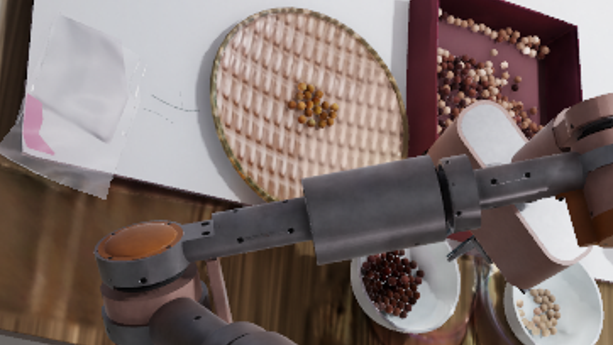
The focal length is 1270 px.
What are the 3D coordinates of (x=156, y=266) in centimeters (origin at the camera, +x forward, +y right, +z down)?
(82.7, -9.7, 6.1)

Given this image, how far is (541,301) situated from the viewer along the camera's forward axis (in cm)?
126.8

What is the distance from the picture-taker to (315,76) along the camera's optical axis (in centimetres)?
121.9

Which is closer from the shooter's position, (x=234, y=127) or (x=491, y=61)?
(x=234, y=127)

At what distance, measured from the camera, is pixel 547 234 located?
981mm

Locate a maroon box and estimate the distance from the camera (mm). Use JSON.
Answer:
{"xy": [552, 95], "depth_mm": 1358}

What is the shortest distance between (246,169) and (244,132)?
0.039 metres

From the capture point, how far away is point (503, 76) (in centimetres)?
133.1

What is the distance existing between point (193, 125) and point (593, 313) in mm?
448

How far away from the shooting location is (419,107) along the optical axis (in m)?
1.248

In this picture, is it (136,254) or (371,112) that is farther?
(371,112)

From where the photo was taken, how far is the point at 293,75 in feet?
3.955

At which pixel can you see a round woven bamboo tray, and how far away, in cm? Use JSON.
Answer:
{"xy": [251, 110], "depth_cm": 116.4}

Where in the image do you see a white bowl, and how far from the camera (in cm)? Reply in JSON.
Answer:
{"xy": [571, 281], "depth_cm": 128.1}

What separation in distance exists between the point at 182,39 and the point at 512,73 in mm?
389

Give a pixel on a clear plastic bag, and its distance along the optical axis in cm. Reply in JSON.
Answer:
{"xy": [88, 115], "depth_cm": 107.7}

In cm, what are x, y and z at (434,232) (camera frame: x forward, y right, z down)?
(83.8, 8.4, 4.0)

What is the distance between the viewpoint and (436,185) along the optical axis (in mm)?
830

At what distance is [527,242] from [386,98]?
0.304 m

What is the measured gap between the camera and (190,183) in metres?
1.111

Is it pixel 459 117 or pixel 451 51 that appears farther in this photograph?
pixel 451 51
